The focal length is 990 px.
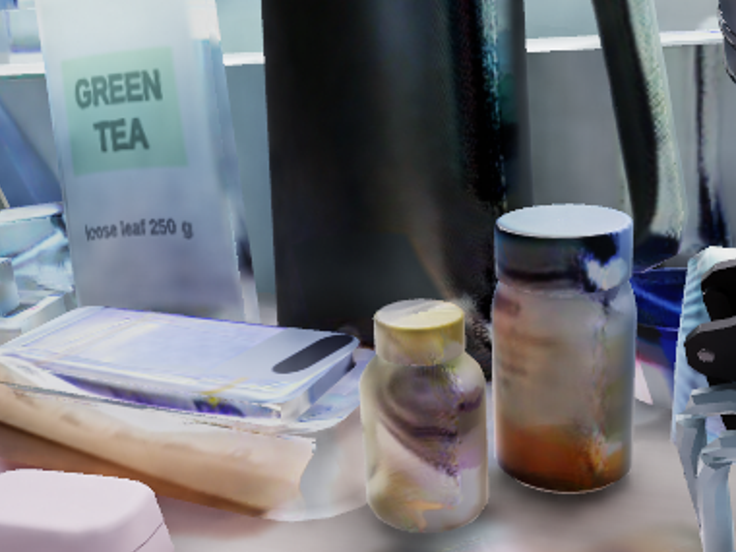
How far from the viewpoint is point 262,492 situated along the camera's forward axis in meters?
0.40

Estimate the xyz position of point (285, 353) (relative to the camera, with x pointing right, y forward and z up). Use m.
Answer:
(-0.038, 0.453, -0.036)

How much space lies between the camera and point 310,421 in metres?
0.41

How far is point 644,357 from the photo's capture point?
0.46 m

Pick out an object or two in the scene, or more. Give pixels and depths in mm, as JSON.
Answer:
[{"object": "translucent jar", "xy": [551, 448], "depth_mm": 394}, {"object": "small cream-yellow bottle", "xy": [413, 361], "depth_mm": 363}, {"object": "pale pink earbud case", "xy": [92, 539], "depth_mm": 341}]

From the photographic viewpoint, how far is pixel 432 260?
1.580 feet

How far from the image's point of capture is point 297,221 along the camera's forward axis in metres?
0.50

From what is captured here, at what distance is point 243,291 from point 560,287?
243mm

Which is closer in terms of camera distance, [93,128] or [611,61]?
[611,61]

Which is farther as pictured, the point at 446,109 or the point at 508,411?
the point at 446,109

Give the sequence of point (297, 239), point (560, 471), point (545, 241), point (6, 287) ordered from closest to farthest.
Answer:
point (545, 241), point (560, 471), point (297, 239), point (6, 287)

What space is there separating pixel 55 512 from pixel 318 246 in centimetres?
19.5

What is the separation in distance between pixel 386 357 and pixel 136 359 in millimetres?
144

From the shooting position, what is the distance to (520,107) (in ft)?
1.63

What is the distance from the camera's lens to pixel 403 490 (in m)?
0.37

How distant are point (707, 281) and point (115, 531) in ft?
0.70

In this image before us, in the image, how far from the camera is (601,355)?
15.07 inches

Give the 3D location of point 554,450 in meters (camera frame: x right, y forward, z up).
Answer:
(0.073, 0.394, -0.068)
